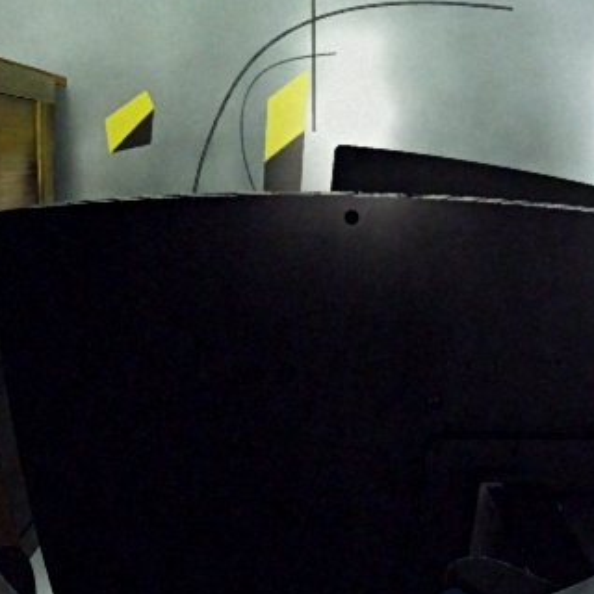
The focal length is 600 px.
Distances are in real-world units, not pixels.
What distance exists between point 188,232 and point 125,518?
0.248 m

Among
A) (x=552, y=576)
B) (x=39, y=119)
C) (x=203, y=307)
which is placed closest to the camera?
(x=552, y=576)

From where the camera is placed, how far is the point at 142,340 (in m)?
0.437

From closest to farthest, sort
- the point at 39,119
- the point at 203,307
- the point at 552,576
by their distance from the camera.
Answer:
the point at 552,576 < the point at 203,307 < the point at 39,119

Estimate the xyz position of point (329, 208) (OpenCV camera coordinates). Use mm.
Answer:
(22, -61, 410)

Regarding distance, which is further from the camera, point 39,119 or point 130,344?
point 39,119

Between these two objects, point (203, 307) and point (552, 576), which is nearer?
point (552, 576)

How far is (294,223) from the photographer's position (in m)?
0.414

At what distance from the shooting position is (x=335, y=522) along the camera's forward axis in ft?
1.501

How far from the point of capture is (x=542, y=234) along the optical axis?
40.2cm

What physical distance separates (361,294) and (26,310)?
10.15 inches

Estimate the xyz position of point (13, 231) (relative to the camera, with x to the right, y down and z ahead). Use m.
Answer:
(-0.217, -0.057, 0.427)

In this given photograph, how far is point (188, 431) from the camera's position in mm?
450

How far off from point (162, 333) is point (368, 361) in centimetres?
15.3

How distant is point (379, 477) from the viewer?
1.466 feet

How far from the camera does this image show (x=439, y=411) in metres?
0.433

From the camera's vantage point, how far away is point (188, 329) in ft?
1.422

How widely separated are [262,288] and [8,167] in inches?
15.24

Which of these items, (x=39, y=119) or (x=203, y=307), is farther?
(x=39, y=119)

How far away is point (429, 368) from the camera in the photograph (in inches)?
16.82

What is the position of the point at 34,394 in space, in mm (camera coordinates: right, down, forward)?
(-216, 74, 453)

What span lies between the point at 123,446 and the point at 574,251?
0.378 meters

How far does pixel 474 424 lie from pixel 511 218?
157 mm
